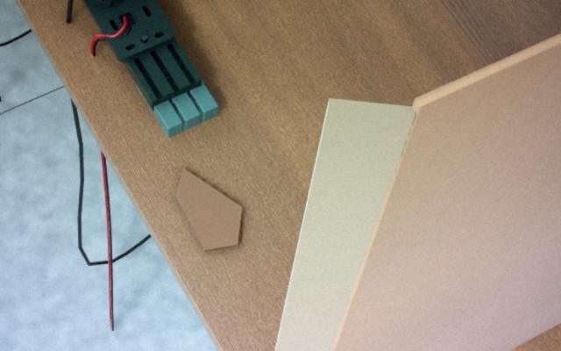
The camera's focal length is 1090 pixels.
Does the width of the cardboard scrap exceed 10 cm? True or false? Answer: false
